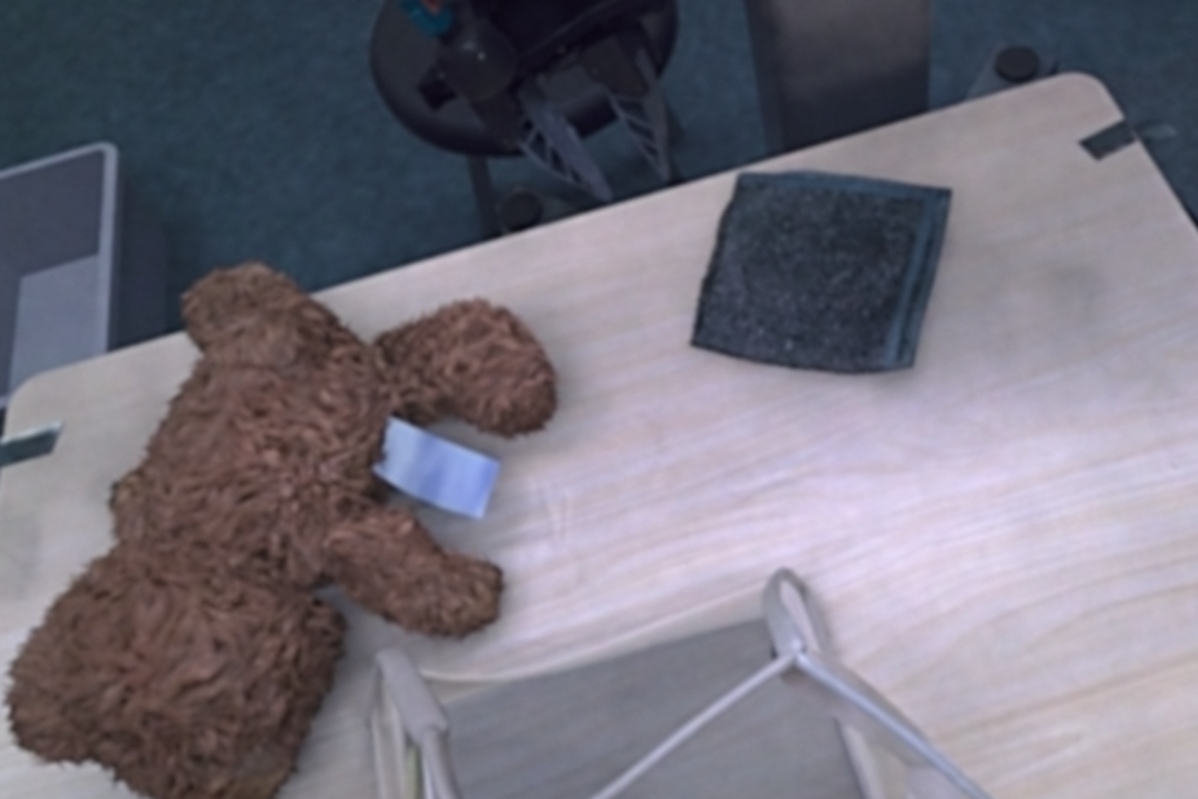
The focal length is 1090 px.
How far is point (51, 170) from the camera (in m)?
1.51
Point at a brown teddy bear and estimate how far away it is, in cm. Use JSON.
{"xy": [285, 503], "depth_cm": 57.4}
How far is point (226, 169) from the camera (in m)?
1.71
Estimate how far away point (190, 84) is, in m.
1.82
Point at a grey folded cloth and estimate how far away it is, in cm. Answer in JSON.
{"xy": [775, 305], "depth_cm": 71.2}
